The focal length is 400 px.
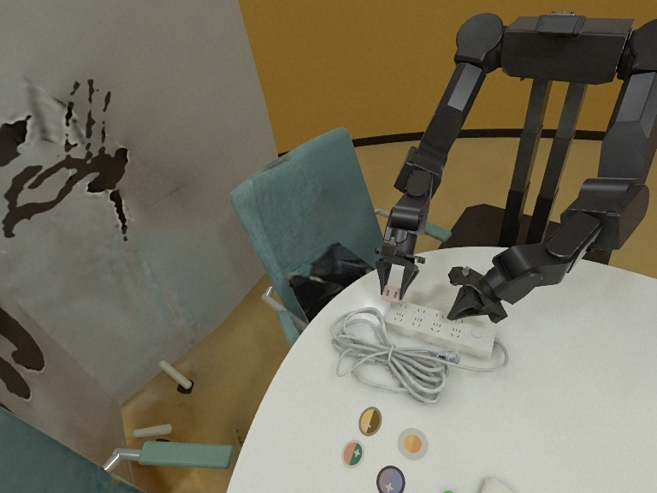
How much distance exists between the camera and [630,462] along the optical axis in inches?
25.89

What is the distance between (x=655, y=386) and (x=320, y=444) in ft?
2.056

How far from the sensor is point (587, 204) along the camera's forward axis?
0.807 meters

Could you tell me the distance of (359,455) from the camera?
2.364 ft

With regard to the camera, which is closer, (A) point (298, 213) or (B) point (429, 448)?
(B) point (429, 448)

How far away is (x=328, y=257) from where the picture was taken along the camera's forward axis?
4.141 feet

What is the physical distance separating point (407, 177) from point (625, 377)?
62.2cm

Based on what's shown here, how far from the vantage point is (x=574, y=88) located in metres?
1.115

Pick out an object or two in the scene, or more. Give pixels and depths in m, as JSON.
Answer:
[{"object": "white power strip", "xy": [436, 322], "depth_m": 0.869}, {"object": "round token", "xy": [350, 449], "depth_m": 0.730}, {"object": "grey cable coil", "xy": [381, 352], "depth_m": 0.819}]

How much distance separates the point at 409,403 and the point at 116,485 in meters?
0.700

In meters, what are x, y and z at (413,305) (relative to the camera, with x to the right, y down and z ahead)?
(0.192, 0.134, 0.909)

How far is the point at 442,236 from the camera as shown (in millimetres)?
1321

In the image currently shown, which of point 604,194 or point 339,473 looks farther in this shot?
point 604,194

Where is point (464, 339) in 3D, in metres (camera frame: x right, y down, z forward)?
(0.280, 0.191, 0.829)

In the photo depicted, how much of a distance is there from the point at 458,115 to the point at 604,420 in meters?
0.778

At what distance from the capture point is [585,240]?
746 millimetres

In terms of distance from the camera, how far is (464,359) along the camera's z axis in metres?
0.831

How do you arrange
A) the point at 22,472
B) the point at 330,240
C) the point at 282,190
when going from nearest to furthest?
the point at 22,472, the point at 282,190, the point at 330,240
